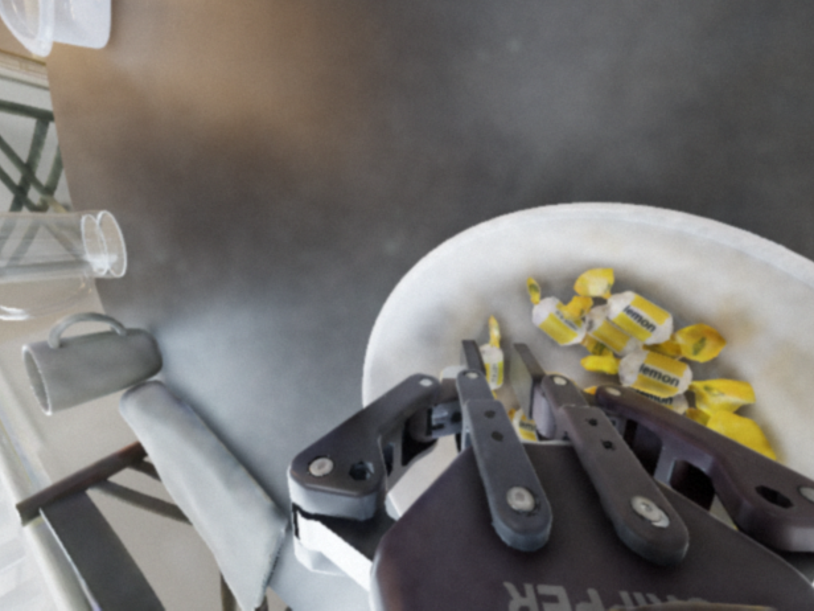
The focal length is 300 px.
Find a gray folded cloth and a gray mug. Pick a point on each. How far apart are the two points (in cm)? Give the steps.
Gray folded cloth: pixel (227, 529), depth ≈ 36.6 cm
Gray mug: pixel (97, 374), depth ≈ 37.2 cm
Difference in the image plane ≈ 24.8 cm
Depth difference = 37.2 − 36.6 = 0.6 cm
Total distance = √(difference in the image plane² + depth difference²) = √(24.8² + 0.6²) = 24.8 cm
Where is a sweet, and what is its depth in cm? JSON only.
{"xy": [545, 315], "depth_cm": 14.4}
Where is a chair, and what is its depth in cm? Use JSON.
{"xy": [65, 508], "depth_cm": 48.1}
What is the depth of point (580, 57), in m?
0.137
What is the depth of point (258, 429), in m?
0.341
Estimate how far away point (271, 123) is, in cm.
24.2
